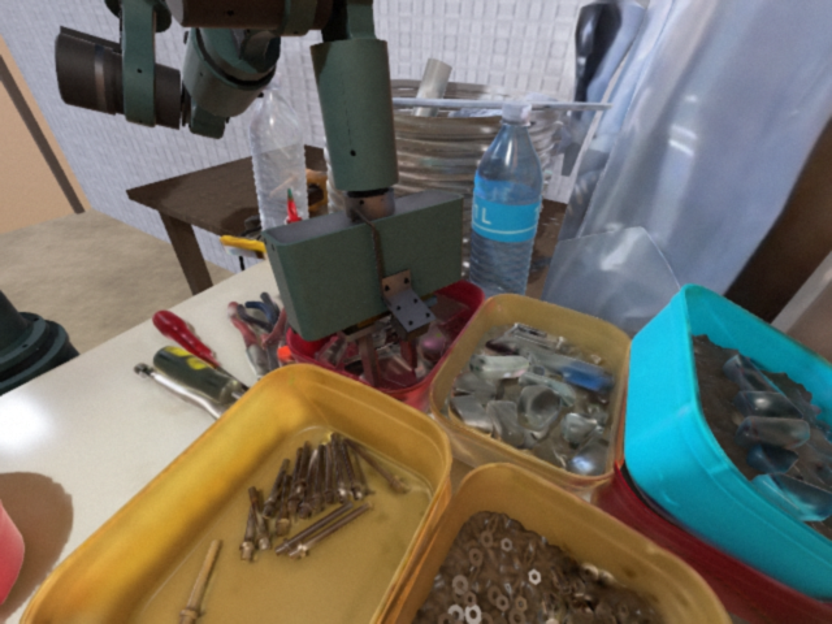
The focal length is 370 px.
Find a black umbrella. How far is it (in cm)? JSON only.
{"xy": [594, 64], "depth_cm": 55.9}
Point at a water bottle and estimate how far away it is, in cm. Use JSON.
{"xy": [514, 212], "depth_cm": 42.8}
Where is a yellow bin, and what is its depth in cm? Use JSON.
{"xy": [681, 603], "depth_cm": 22.6}
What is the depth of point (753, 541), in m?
0.216
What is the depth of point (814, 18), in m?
0.317
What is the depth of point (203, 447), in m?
0.250
